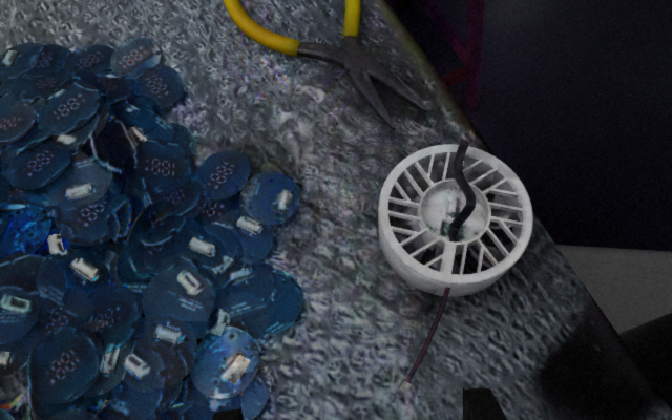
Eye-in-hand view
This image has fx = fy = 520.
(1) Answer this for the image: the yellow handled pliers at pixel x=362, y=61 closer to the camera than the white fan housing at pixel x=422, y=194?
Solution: no
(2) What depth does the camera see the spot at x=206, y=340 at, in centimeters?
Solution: 25.3 cm
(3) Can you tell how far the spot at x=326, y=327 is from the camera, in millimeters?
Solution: 262 mm
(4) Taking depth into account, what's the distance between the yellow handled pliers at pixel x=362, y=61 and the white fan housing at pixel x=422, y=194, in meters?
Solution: 0.104 m
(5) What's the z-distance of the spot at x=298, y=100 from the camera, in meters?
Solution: 0.319 m
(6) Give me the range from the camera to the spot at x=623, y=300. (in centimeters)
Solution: 73.3 cm
